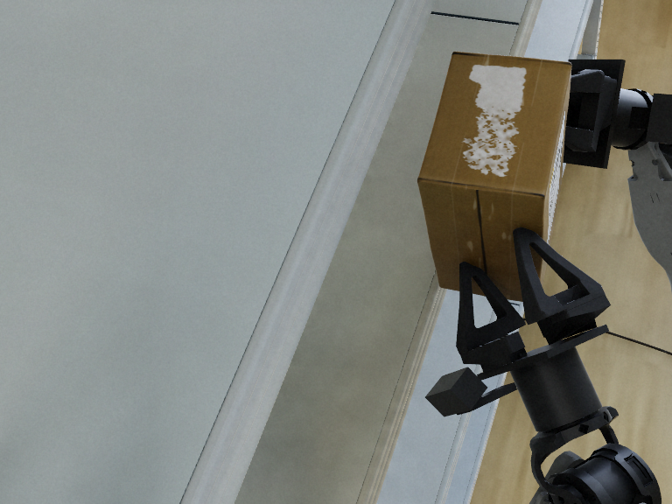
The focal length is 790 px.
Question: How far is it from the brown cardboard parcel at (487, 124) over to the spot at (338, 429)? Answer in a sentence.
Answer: It's about 0.328 m.

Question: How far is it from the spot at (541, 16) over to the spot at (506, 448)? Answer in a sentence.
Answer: It's about 1.041 m.

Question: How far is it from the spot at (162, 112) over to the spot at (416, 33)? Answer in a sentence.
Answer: It's about 0.185 m.

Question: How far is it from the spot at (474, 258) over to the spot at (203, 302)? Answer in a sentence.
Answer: It's about 0.320 m.

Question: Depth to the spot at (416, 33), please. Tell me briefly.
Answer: Somewhere near 0.553 m.

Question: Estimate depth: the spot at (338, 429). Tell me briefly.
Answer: Maybe 0.761 m.

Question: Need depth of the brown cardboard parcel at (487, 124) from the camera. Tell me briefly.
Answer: Around 0.618 m.

